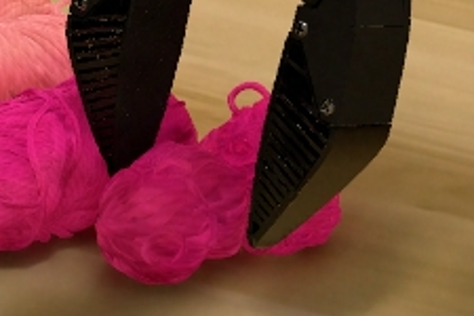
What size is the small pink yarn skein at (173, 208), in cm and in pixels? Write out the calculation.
Actual span ≈ 4.4 cm
Opposite edges: (154, 284), (189, 145)
Apparent span = √((189 - 154)² + (284 - 145)²) = 143 px
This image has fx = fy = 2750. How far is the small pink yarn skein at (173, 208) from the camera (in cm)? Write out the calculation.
Distance = focal length × actual span / apparent span = 2750 × 4.4 / 143 = 84.6 cm
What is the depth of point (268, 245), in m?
0.834
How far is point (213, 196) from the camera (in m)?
0.847
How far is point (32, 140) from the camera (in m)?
0.854
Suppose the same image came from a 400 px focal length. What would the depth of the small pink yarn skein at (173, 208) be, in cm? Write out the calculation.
Distance = focal length × actual span / apparent span = 400 × 4.4 / 143 = 12.3 cm
